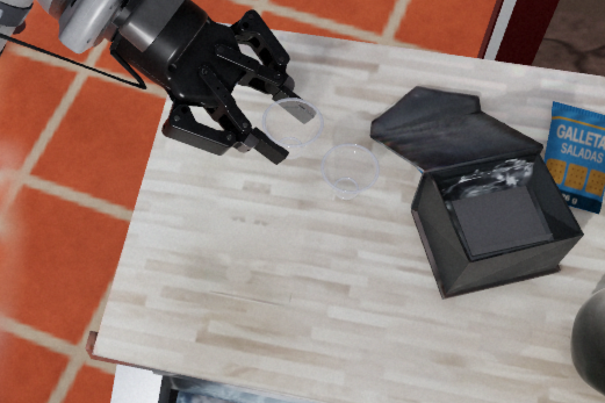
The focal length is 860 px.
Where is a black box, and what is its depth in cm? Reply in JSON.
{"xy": [434, 137], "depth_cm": 79.9}
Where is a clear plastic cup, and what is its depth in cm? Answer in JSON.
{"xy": [308, 127], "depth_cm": 75.7}
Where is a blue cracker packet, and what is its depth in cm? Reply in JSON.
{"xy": [576, 164], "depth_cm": 80.3}
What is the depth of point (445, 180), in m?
0.74
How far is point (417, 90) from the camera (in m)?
0.86
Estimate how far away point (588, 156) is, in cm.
80.7
